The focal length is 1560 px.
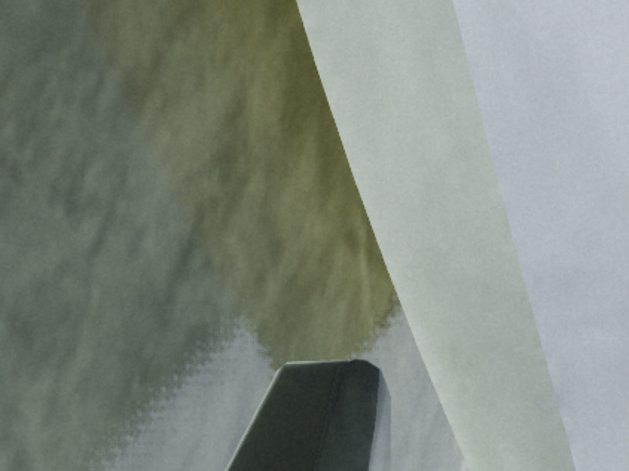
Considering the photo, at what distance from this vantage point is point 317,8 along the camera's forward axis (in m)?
0.08

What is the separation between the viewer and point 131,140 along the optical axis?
0.440ft

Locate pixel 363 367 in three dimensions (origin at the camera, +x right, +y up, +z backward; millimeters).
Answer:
(3, -7, -85)

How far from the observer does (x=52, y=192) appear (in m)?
0.13

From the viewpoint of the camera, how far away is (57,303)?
0.13 m

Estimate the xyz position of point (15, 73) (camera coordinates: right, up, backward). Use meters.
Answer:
(-0.022, 0.012, -0.119)

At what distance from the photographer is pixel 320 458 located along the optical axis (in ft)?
0.25

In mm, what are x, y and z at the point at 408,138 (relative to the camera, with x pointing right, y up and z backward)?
(5, 5, -84)

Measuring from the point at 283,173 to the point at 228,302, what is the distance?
0.01m

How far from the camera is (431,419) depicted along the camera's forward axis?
20.7 centimetres

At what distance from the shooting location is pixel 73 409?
13.2cm

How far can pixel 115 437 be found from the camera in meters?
0.14

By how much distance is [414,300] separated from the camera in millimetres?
101
